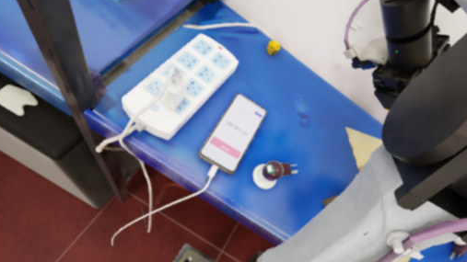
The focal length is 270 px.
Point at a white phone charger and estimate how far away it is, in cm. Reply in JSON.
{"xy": [175, 85], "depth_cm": 40.6}
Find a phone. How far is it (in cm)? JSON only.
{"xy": [234, 122], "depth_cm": 51.9}
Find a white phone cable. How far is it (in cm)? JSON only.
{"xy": [210, 172], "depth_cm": 46.4}
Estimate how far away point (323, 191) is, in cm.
55.4
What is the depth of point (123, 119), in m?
0.45
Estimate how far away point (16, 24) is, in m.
0.44
